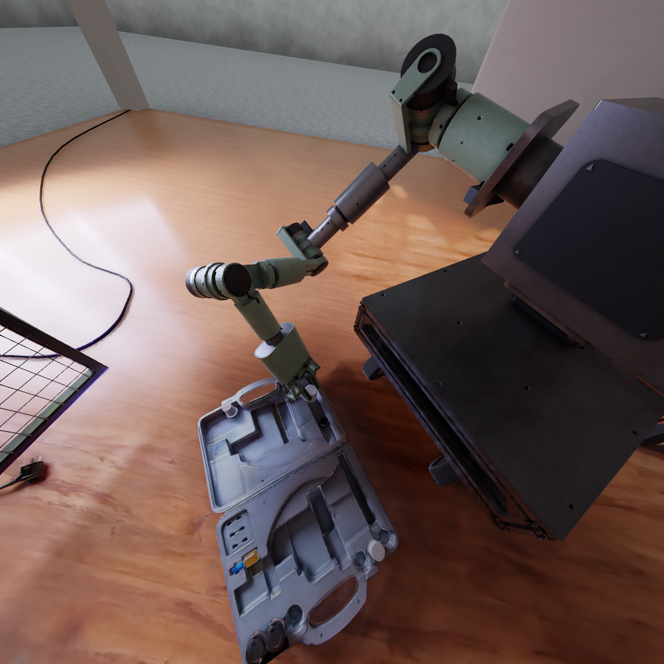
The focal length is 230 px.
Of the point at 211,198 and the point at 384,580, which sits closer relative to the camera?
the point at 384,580

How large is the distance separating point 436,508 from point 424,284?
637 millimetres

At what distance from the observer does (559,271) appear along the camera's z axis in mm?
339

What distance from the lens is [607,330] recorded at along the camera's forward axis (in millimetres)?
319

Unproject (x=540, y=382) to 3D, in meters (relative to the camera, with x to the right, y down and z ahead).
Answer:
(0.437, 0.105, 0.474)

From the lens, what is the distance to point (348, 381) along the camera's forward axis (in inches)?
33.25

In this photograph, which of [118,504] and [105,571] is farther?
[118,504]

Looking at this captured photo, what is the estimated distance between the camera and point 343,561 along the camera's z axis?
1.760ft

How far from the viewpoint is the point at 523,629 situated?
20.76 inches

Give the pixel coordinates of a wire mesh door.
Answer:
(81, 358)

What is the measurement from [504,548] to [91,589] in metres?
1.01

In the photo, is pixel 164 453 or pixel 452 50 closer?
pixel 452 50

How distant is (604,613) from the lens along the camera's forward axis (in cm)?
55.2

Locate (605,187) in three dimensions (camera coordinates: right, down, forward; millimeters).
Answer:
(331, -175, 273)

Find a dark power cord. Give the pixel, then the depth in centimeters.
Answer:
(111, 328), 88.5 centimeters

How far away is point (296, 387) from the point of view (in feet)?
1.76

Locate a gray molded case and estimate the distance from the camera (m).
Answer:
(277, 484), 0.577 m

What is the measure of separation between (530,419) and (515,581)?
497mm

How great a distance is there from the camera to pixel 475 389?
1.489 ft

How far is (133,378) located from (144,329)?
213 mm
